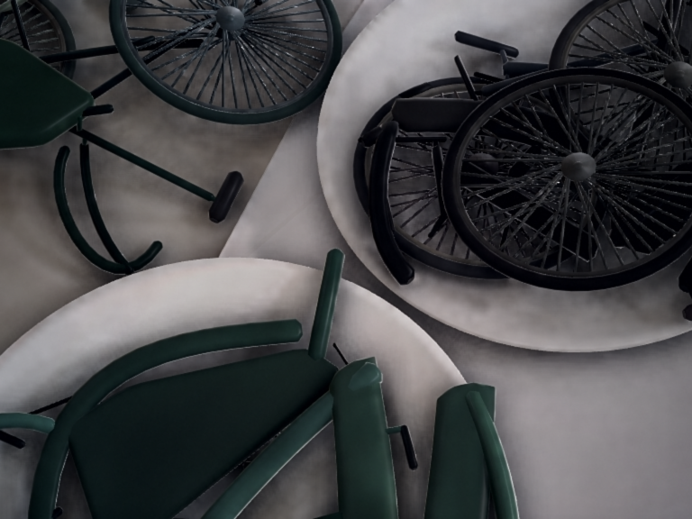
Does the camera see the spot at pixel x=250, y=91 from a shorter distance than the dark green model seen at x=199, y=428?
nope
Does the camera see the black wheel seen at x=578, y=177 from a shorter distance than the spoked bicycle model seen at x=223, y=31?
yep
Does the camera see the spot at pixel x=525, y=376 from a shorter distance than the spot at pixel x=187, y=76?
yep
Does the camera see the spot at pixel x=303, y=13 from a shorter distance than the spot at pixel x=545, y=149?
nope
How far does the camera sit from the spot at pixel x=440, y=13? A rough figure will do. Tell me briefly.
Measured from the camera, the spot at pixel x=440, y=13 is 35 cm away.
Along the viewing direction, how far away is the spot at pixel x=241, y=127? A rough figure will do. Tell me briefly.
In this image, the depth of the spot at pixel x=241, y=127 is roughly 35 cm.
